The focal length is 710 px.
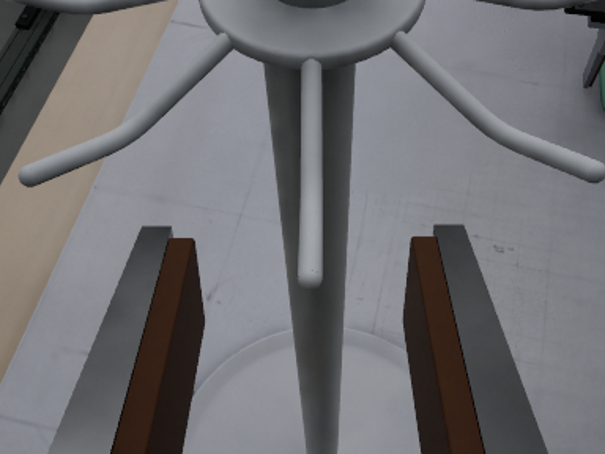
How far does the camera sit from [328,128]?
147 millimetres

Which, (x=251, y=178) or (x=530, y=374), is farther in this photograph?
(x=251, y=178)

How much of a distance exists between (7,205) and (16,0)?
0.532 m

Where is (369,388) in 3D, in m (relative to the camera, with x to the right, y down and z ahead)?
(0.047, 0.113, 0.498)

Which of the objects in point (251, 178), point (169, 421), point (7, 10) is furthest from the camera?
point (7, 10)

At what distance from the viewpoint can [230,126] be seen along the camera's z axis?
0.631 metres

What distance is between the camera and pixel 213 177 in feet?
1.981

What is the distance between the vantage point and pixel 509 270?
0.554 m

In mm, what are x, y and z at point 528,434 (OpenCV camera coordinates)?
(20, 19, 64)

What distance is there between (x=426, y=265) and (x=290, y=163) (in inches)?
3.11

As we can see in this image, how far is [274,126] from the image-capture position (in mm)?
152

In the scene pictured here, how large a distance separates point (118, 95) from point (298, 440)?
375mm

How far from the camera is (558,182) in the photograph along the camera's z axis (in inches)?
23.45

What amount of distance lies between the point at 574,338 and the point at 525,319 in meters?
0.037

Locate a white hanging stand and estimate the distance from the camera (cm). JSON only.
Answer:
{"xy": [256, 409], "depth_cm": 49.2}

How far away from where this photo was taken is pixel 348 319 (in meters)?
0.536

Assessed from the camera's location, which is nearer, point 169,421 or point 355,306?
point 169,421

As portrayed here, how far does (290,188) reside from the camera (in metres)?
0.167
